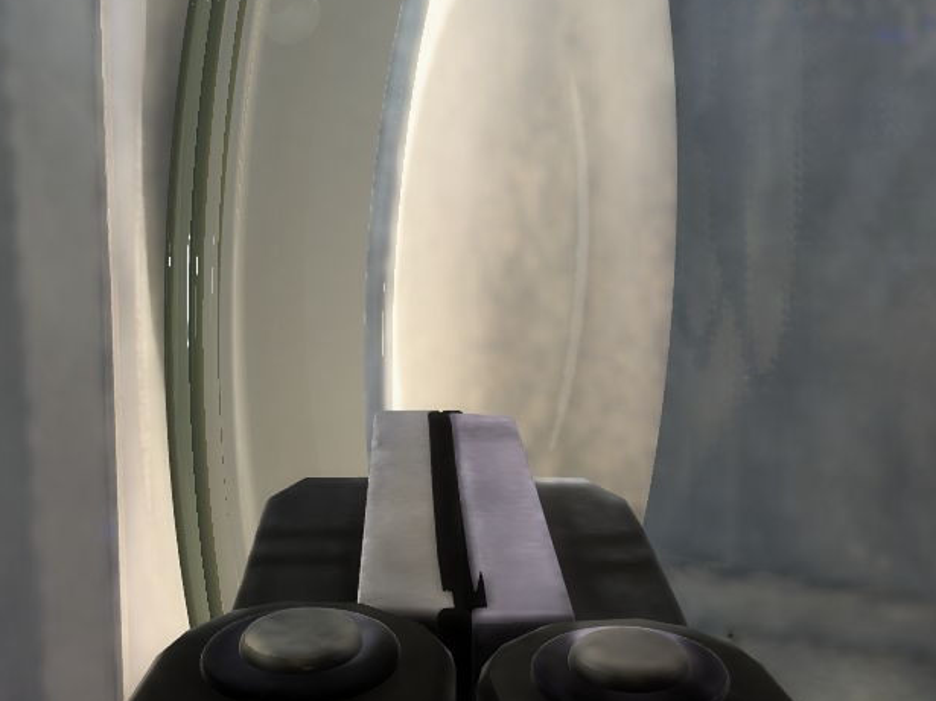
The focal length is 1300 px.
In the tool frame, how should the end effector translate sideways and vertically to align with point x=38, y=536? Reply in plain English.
Shift 4.8 cm left and 2.4 cm down.
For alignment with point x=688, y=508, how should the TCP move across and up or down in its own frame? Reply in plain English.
You'd move 8.6 cm right and 10.7 cm down.
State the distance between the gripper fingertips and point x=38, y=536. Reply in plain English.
Roughly 8.3 cm.
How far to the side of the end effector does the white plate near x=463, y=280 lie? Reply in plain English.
0.8 cm right.
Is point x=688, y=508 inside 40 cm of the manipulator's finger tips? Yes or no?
yes
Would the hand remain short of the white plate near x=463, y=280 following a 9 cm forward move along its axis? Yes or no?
yes
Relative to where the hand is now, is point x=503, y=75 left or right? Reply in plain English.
Pretty sure it's right.
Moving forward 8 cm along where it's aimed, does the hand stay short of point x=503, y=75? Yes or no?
yes
